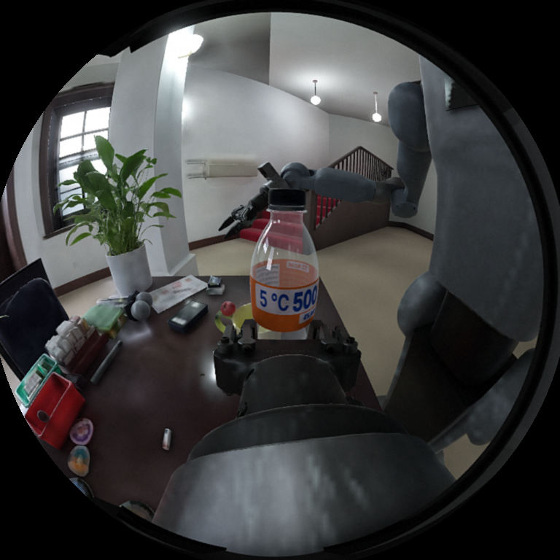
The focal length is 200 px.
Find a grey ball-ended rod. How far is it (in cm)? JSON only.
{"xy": [133, 313], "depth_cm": 42.8}
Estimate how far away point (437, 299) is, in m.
0.240
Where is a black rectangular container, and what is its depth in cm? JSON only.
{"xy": [182, 321], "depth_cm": 44.4}
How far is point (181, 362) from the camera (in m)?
0.359
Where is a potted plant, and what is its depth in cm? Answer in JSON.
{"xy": [120, 259], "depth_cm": 50.5}
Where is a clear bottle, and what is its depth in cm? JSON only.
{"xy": [281, 314], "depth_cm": 16.6}
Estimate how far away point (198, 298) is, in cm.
58.3
